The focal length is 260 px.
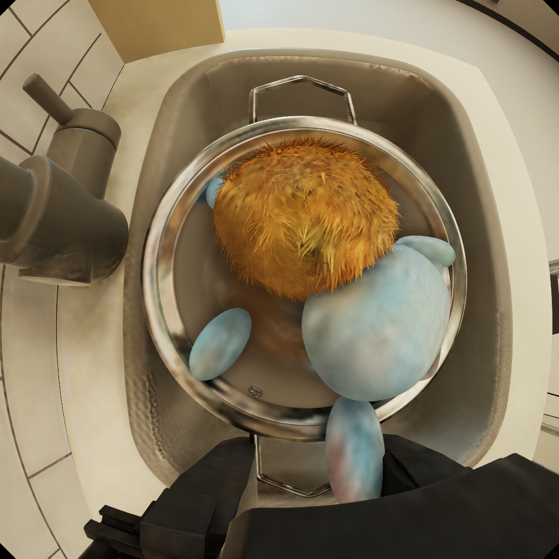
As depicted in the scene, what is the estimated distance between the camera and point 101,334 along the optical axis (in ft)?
0.33

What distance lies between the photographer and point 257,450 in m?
0.07

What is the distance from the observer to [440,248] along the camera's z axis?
65mm

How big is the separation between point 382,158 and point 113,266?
110 millimetres

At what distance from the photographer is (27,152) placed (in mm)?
70

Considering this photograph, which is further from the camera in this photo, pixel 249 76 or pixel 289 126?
pixel 249 76

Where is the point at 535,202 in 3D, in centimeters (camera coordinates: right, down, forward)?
(16.2, -4.9, 10.6)

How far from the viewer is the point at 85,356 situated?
0.10 m

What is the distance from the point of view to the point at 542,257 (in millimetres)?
102

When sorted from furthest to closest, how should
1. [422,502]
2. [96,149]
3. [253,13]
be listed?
[253,13] > [96,149] > [422,502]

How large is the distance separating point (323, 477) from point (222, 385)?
78 mm

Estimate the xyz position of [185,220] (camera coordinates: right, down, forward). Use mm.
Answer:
(-29, -18, 77)

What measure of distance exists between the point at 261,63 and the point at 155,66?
72mm

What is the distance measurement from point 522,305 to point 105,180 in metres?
0.21

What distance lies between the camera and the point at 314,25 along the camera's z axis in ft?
3.18

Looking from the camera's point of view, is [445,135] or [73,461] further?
[445,135]

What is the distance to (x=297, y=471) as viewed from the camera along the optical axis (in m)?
0.11

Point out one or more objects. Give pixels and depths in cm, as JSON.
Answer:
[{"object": "tap lever", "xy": [58, 113], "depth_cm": 6.0}, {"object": "plush toy", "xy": [348, 219], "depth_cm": 4.6}]
